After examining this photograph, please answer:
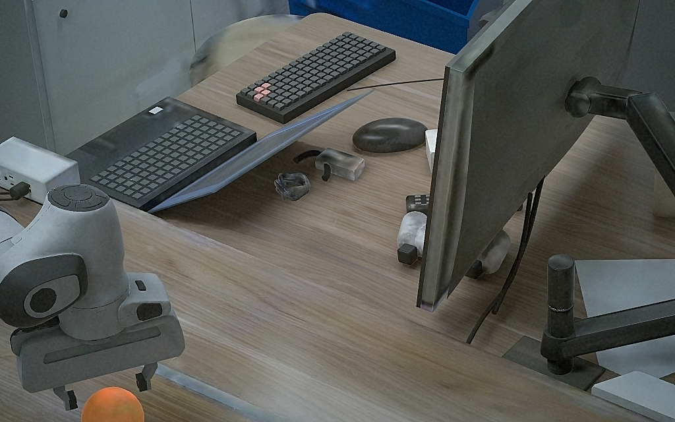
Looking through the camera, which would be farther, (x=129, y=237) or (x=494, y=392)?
(x=129, y=237)

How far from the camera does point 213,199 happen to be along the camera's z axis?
291.4cm

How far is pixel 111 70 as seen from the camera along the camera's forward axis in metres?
4.179

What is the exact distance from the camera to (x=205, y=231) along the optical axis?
2.842m

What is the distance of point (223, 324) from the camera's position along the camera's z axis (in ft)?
8.383

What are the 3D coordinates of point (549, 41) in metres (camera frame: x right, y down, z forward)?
(0.280, -0.224, 2.507)

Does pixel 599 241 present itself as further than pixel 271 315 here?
Yes

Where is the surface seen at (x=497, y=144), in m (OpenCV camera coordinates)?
(0.207, -0.087, 2.463)

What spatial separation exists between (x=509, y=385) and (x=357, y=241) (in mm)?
462

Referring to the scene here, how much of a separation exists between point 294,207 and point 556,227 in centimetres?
39.8

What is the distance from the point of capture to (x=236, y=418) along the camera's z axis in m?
2.391

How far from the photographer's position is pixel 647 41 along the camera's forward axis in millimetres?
3503

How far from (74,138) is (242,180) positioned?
4.202 ft

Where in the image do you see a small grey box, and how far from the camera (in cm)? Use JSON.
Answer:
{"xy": [348, 165], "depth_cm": 294.0}

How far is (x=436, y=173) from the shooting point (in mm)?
2425

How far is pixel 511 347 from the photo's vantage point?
8.383 feet

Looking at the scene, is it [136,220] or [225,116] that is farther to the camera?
[225,116]

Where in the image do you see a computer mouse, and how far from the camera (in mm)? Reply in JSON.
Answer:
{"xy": [389, 136], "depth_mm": 2986}

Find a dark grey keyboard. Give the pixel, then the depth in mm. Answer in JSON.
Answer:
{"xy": [336, 72], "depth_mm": 3170}

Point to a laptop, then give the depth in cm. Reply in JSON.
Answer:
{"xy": [157, 154], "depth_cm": 299.5}

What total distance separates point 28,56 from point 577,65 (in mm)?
1688
